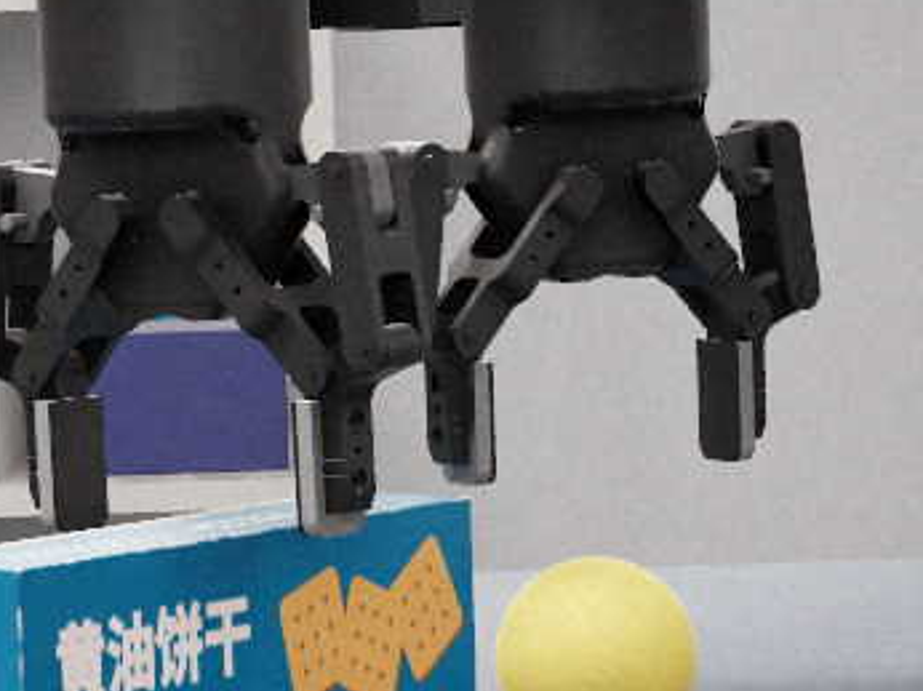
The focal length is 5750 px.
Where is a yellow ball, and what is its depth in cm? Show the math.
Location: (582, 654)
Edges: (496, 657), (696, 657)
Apparent size = 696 - 496 = 200 px
True size: about 6.1 cm
Depth = focal length * true size / apparent size = 5750 * 6.1 / 200 = 175.4 cm
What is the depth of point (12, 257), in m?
1.62
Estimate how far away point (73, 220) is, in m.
1.60
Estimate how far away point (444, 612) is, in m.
1.65
